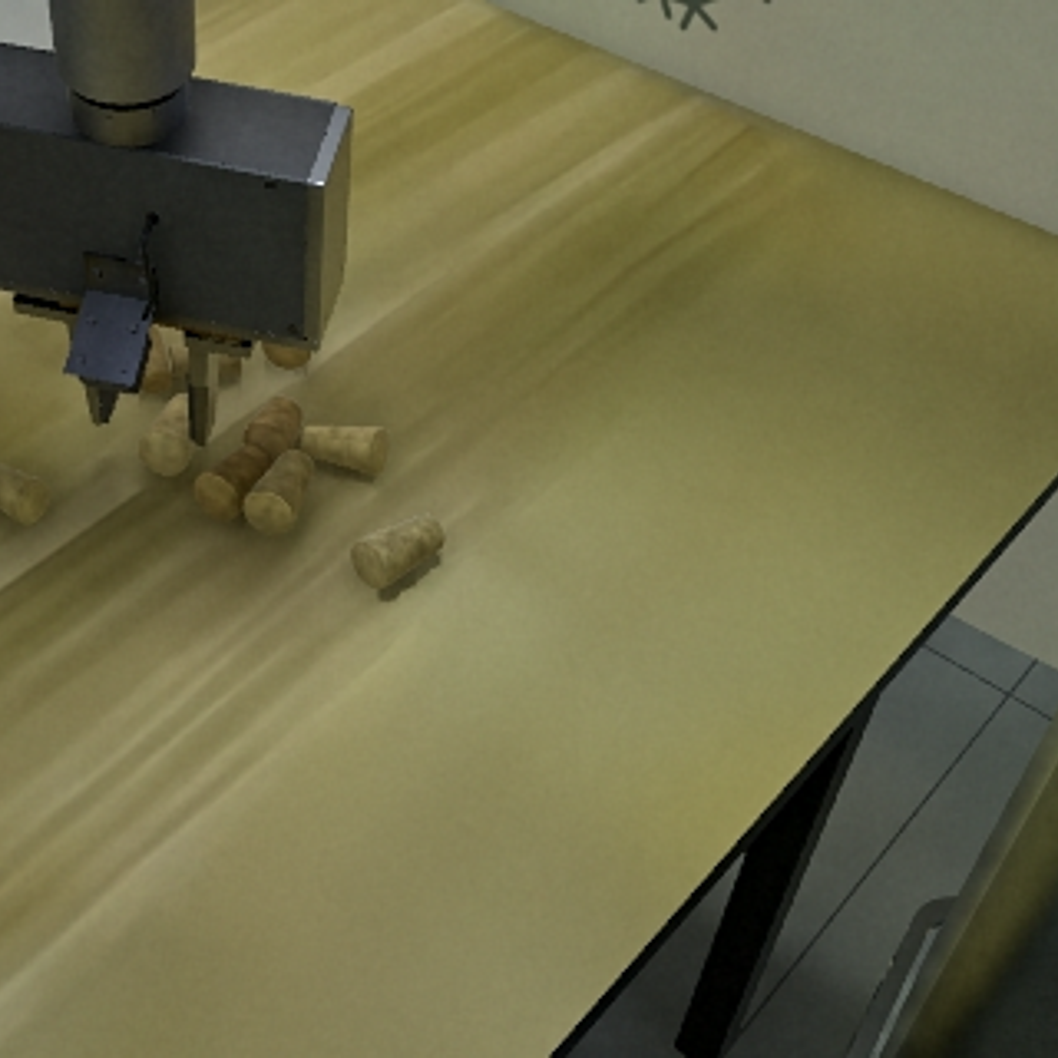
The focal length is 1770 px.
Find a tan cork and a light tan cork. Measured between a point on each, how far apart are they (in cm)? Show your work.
Tan cork: at (276, 504), depth ≈ 73.3 cm
Light tan cork: at (176, 444), depth ≈ 75.6 cm
Difference in the image plane ≈ 5.0 cm
Depth difference = 75.6 - 73.3 = 2.3 cm
Distance = sqrt(difference in the image plane^2 + depth difference^2) = sqrt(5.0^2 + 2.3^2) = 5.5 cm
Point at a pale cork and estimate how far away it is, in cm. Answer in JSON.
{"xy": [355, 447], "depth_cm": 76.4}
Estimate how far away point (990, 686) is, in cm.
169.5
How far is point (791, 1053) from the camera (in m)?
1.408
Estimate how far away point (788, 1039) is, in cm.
141.6
